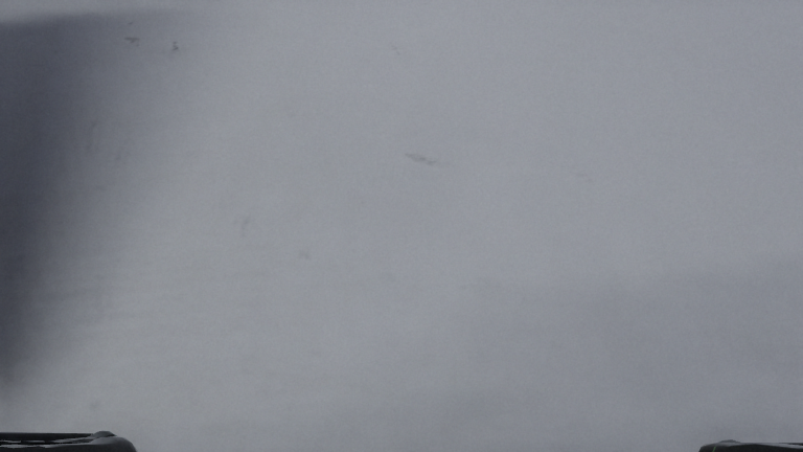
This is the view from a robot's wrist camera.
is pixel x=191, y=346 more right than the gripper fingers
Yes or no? No.
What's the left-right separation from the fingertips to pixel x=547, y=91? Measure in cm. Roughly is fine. right 5
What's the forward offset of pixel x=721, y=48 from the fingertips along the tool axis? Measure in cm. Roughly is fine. 17
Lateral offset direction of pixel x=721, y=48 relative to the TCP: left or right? right
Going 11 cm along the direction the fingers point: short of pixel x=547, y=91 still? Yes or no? Yes.
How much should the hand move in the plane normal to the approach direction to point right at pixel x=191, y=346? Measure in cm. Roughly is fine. left 5, then down 2
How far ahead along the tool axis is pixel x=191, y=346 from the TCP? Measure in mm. 51
